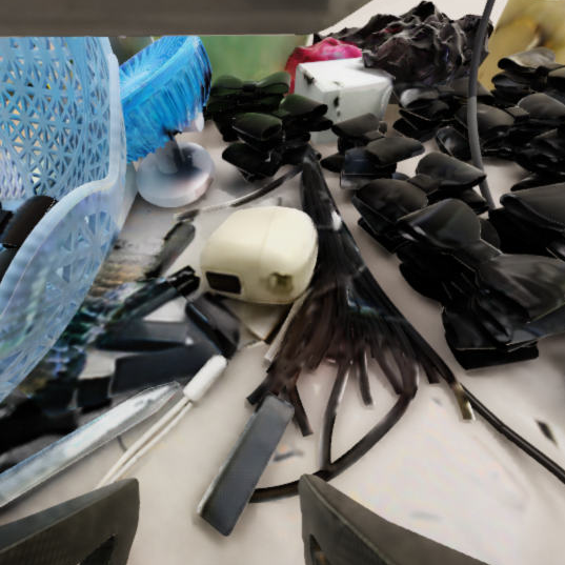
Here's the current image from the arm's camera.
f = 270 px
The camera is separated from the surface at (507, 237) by 16.6 cm.
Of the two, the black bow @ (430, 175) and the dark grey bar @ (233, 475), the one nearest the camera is the dark grey bar.
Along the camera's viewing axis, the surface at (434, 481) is 10.1 cm out.
